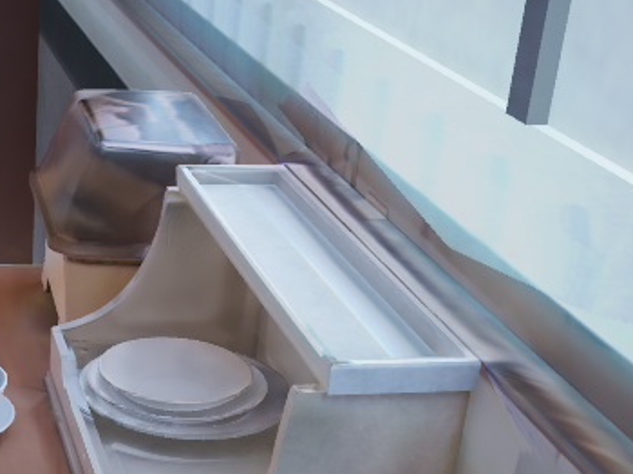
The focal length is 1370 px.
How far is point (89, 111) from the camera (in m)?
1.80
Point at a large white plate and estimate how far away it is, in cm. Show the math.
Position in the image: (170, 366)
Edges: (99, 374), (252, 374)
Size in pixels = 252 - 99 = 153 px
Physical size ~ 18.0 cm
Distance from the camera = focal length * physical size / size in pixels = 1370 * 18.0 / 153 = 161.2 cm
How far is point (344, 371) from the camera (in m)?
1.12
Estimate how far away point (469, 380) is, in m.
1.16
